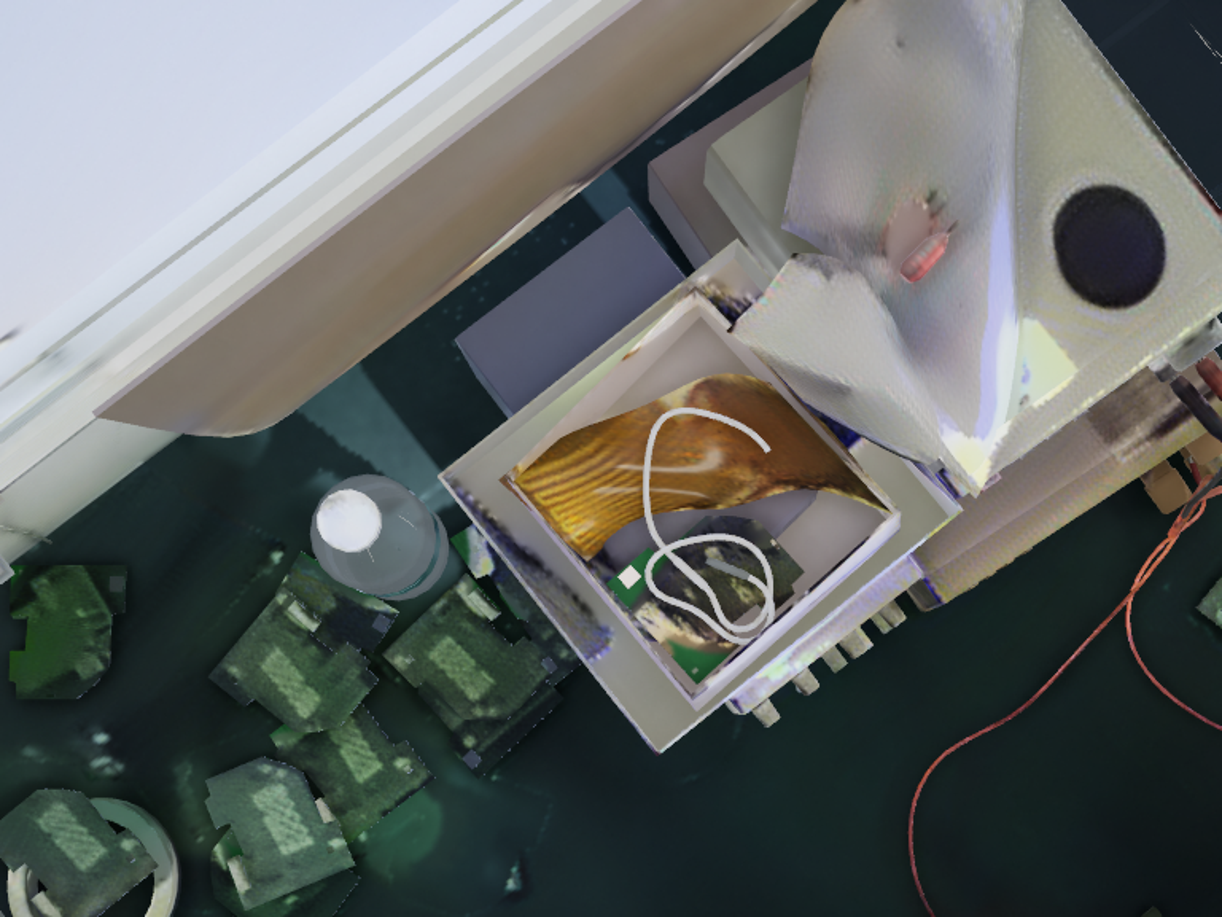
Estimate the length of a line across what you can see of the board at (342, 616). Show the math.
Actual size ≈ 6.9 cm
Edges: (283, 580), (380, 640)
Size in pixels = √((380 − 283)² + (640 − 580)²) = 114 px
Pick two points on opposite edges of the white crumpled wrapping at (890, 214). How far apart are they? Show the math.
Actual size ≈ 12.5 cm
Edges: (789, 183), (1016, 254)
Size in pixels = √((1016 − 789)² + (254 − 183)²) = 238 px
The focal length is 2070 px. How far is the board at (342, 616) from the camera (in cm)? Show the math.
Distance = focal length × actual size / size in pixels = 2070 × 6.9 / 114 = 125.3 cm
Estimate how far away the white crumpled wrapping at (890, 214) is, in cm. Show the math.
Distance = focal length × actual size / size in pixels = 2070 × 12.5 / 238 = 108.7 cm
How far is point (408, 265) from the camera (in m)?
0.979
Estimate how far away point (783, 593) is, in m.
1.070
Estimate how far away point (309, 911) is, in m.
1.226
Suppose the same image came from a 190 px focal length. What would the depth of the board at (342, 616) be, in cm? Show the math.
Distance = focal length × actual size / size in pixels = 190 × 6.9 / 114 = 11.5 cm
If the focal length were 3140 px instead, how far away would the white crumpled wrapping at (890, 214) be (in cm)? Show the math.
Distance = focal length × actual size / size in pixels = 3140 × 12.5 / 238 = 164.9 cm
